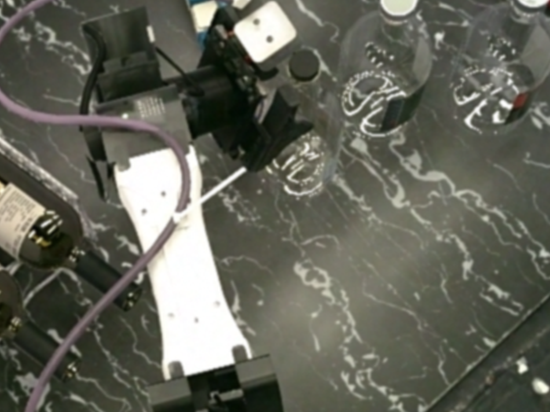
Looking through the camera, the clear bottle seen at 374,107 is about 1.29 m away.
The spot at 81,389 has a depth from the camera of 1.28 m.
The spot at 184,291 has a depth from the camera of 0.88 m.
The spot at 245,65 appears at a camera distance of 1.04 m.
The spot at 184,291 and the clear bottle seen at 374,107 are 0.47 m apart.
